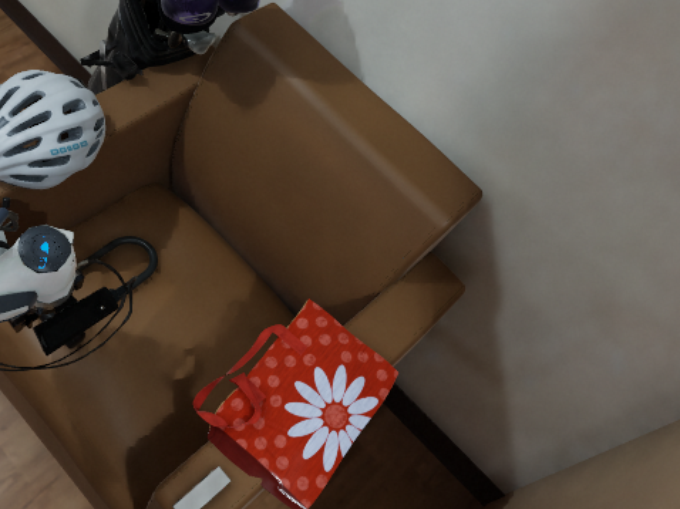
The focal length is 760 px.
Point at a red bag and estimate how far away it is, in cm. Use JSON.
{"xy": [322, 401], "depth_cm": 122.2}
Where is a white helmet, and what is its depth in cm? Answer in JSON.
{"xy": [0, 159], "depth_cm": 126.7}
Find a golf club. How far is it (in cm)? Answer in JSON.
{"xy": [189, 12], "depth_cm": 123.2}
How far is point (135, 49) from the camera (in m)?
1.51
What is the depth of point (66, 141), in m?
1.29
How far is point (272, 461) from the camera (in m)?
1.17
